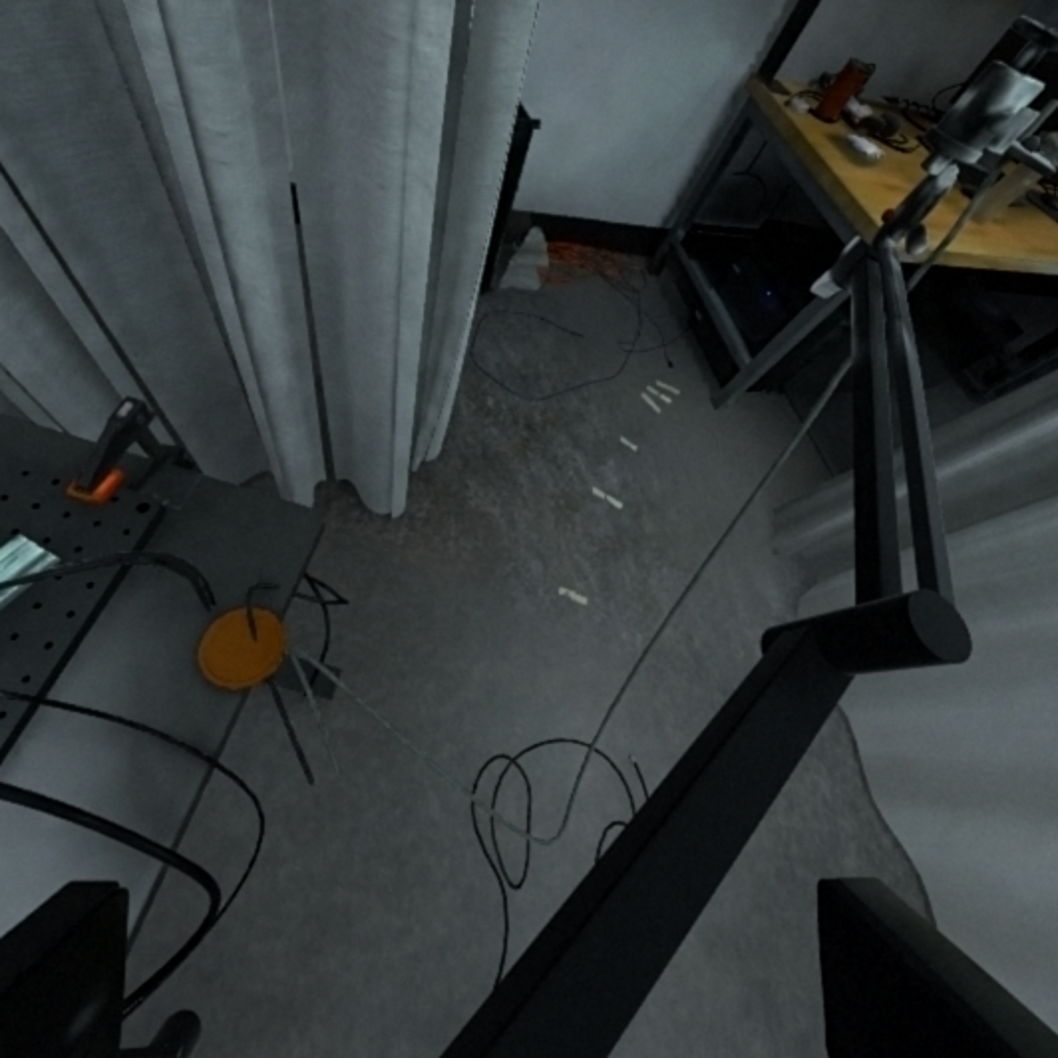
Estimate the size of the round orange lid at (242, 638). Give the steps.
Real size ~ 6.7 cm
Endpoints: (242, 608), (242, 687)
Size in pixels = 687 - 608 = 79 px
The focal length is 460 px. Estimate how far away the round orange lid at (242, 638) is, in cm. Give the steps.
Depth = focal length * real size / size in pixels = 460 * 6.7 / 79 = 39.0 cm
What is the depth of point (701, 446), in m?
1.86
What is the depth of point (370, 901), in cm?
100.2
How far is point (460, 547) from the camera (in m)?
1.41
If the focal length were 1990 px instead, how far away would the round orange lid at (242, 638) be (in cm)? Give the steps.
Depth = focal length * real size / size in pixels = 1990 * 6.7 / 79 = 168.8 cm
